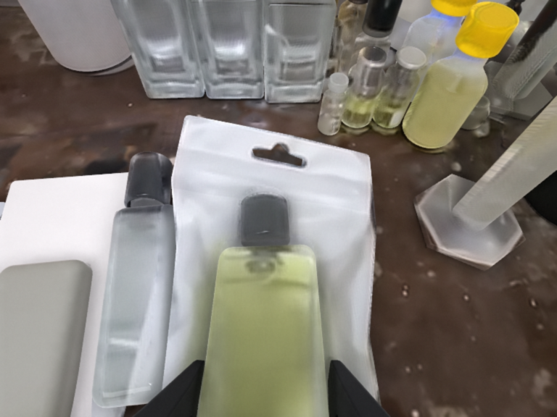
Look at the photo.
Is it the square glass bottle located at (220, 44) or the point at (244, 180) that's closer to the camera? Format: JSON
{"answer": "point at (244, 180)"}

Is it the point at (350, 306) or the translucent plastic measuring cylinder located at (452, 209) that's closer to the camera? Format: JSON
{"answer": "point at (350, 306)"}

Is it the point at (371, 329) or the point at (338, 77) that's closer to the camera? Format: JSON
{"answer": "point at (371, 329)"}

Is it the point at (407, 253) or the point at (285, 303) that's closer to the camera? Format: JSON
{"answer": "point at (285, 303)"}

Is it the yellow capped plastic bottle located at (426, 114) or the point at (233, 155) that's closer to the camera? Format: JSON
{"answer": "point at (233, 155)"}

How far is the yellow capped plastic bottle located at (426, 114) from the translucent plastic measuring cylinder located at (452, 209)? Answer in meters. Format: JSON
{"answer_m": 0.053}

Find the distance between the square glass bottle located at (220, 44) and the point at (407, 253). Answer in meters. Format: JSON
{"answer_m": 0.145}

